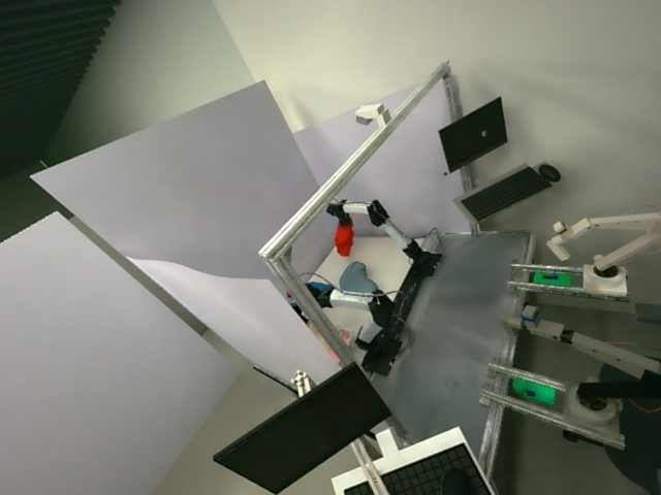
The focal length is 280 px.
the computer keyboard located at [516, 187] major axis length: 0.3 meters
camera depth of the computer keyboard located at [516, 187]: 1.3 meters
